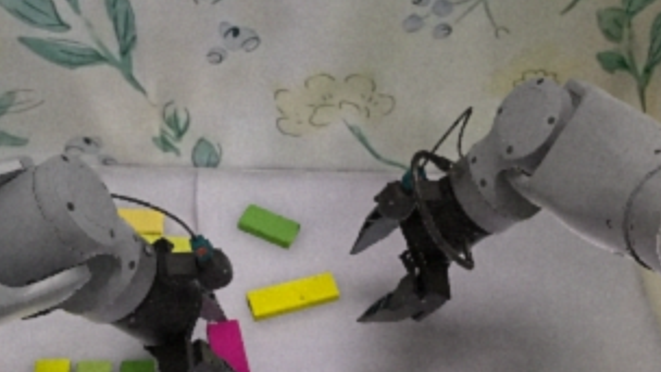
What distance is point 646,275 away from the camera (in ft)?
3.689

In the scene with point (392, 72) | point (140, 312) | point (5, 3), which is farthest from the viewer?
point (392, 72)

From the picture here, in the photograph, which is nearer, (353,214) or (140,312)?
(140,312)

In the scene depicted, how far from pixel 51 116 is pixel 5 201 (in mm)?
364

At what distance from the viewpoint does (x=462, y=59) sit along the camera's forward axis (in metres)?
1.067

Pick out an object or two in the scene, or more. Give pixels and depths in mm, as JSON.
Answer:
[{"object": "long yellow block", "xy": [309, 296], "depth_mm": 1059}, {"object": "green block", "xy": [262, 227], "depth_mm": 1109}]

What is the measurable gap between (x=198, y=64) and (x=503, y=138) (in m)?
0.360

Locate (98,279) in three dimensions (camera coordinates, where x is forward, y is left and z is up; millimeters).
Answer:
(802, 174, -70)

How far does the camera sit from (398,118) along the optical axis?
1.114 metres

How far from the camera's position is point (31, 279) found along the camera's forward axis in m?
0.758

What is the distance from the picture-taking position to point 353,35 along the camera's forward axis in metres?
1.025

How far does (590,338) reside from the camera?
1.075m

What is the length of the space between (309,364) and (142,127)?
31.0cm

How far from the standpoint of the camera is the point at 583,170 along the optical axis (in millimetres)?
728

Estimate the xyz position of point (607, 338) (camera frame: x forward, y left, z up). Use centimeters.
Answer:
(107.7, -29.7, -16.3)

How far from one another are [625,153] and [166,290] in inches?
15.03

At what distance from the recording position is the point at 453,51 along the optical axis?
41.58 inches

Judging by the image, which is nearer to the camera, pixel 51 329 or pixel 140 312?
pixel 140 312
